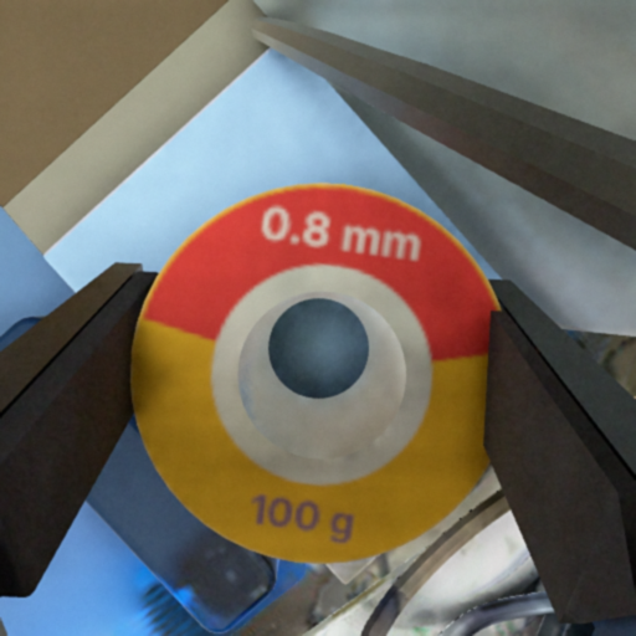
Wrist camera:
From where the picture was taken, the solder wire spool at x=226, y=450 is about 2.5 inches away.
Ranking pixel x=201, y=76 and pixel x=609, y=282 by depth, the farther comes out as pixel x=201, y=76.
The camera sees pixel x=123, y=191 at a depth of 4.3 inches.
